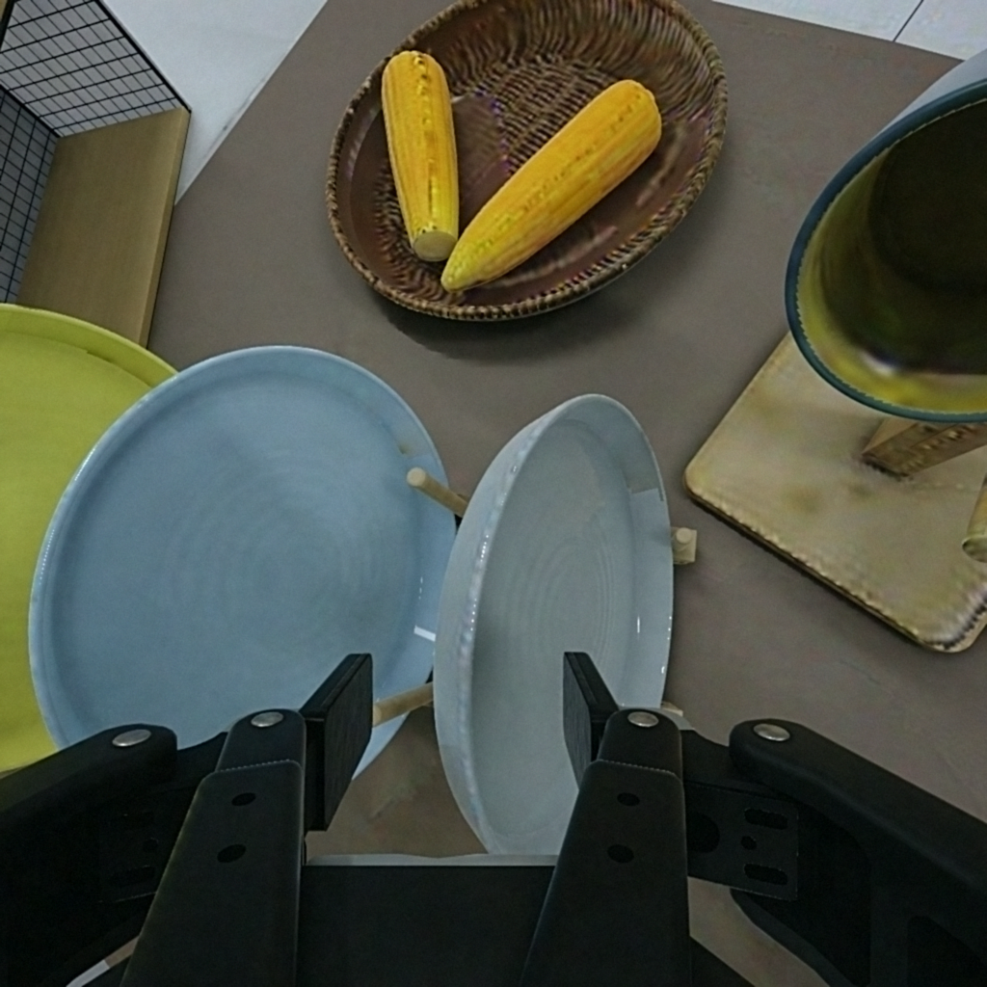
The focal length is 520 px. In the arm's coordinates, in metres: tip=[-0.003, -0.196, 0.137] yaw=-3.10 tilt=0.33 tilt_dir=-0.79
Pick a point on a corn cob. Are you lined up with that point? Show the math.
Corn cob: at (485, 253)
Where the gripper would land: (508, 669)
Error right in the image ≈ -0.032 m
Error up in the image ≈ 0.249 m
Image right, in the arm's axes = (cos(yaw), sin(yaw)) = (cos(-3.10), sin(-3.10)) = (-0.999, -0.042)
Image up, in the arm's axes = (-sin(yaw), cos(yaw)) = (0.042, -0.999)
Move = error right * image right + error up * image up = -0.032 * (-0.999, -0.042) + 0.249 * (0.042, -0.999) = (0.042, -0.247) m
Goal = tip + move = (-0.003, -0.196) + (0.042, -0.247) = (0.039, -0.443) m
Length of the move = sqrt(0.042^2 + (-0.247)^2) = 0.251 m
Lined up (within 0.02 m)? 0.251 >= 0.02, so no
